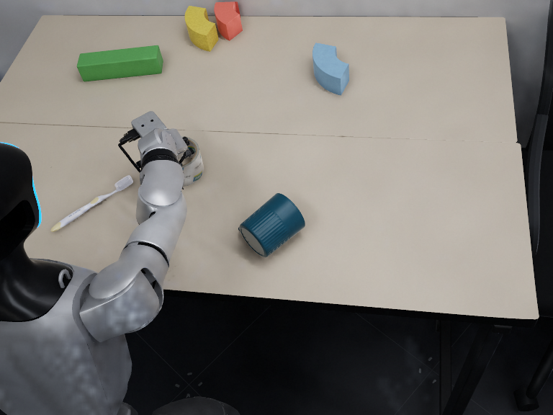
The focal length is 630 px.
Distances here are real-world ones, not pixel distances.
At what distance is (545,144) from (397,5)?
516 mm

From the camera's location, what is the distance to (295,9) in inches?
61.83

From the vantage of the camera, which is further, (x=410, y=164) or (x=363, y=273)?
(x=410, y=164)

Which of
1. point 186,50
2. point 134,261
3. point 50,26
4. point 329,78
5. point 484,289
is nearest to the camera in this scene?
point 134,261

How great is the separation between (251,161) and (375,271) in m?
0.363

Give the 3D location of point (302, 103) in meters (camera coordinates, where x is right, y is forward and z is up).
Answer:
(0.057, 1.384, 0.230)

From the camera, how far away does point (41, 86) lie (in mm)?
1520

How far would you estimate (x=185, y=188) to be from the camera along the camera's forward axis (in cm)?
126.8

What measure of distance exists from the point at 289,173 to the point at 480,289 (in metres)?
0.431

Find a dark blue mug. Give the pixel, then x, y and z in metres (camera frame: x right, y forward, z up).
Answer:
(277,212), at (0.002, 1.106, -0.008)

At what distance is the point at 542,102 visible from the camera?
1494mm

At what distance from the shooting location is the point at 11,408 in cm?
90.8

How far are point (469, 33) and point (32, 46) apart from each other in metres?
1.097

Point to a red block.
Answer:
(232, 21)

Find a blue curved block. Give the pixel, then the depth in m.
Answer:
(339, 73), 1.357 m

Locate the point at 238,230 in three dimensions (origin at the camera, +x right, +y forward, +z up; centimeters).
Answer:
(-7.2, 118.8, -4.4)

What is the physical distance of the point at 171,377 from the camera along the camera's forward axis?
6.105ft

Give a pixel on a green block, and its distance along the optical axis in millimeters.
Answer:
(93,63), 1474 millimeters

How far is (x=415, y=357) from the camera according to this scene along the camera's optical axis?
1817 mm

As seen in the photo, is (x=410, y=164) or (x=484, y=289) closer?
(x=484, y=289)

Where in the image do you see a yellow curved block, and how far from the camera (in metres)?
(207, 41), 1.508 metres

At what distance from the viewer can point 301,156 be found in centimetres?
128.7

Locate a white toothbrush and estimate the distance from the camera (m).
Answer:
[127,179], 1.276 m
